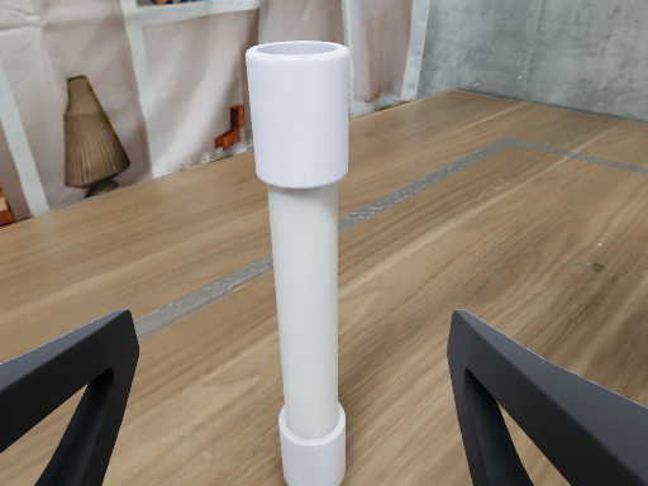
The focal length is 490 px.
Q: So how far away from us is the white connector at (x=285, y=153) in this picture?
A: 6.2 inches
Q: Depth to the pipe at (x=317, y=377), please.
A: 8.4 inches
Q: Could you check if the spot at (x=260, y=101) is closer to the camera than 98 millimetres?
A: no
